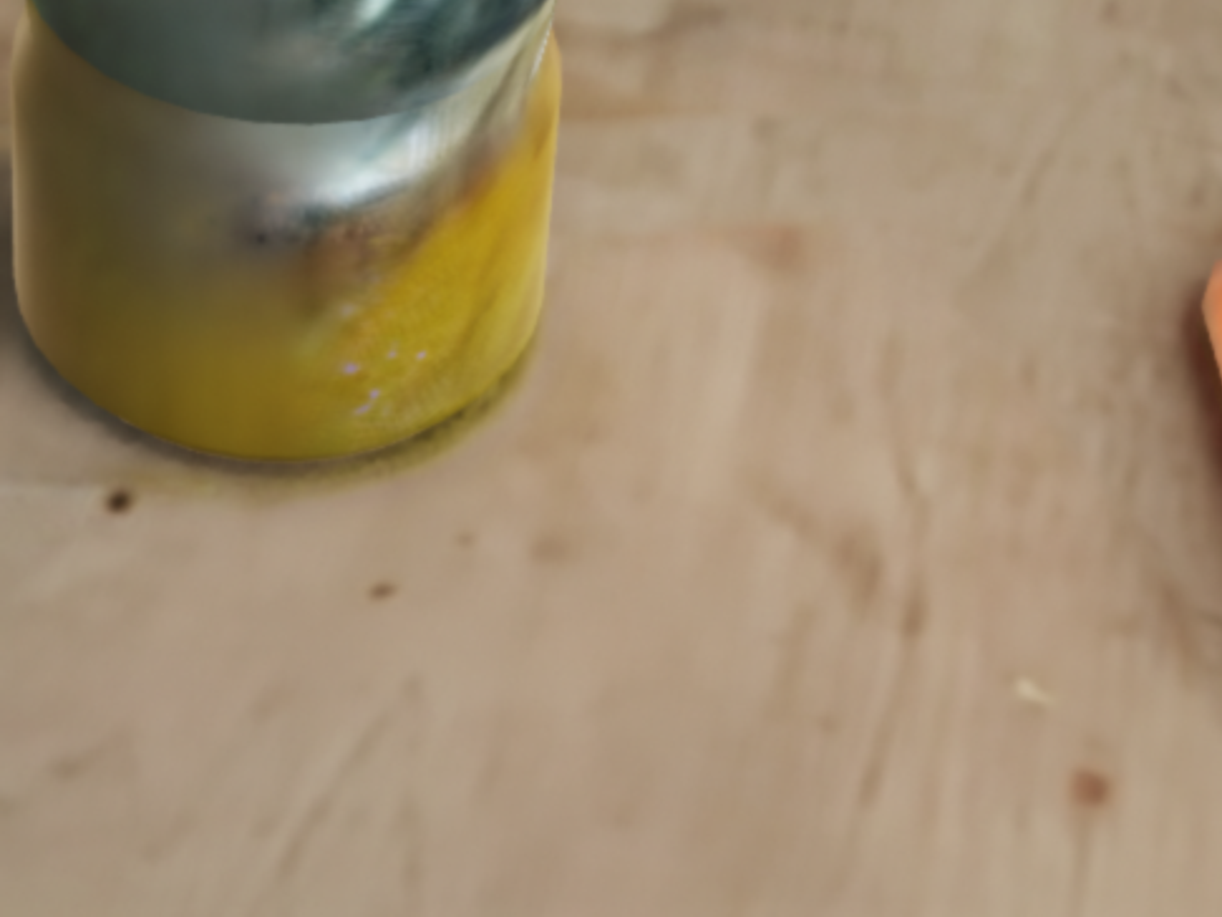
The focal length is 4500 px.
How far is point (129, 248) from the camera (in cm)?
47.7
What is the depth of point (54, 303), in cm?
49.2
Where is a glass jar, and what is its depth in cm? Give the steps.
Pixel: (354, 260)
Opposite edges: (12, 224), (548, 232)
Size in pixels = sqrt((548 - 12)**2 + (232 - 224)**2) = 536 px
Physical size ~ 5.9 cm
Depth = focal length * physical size / size in pixels = 4500 * 5.9 / 536 = 49.5 cm
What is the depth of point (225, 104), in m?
0.460
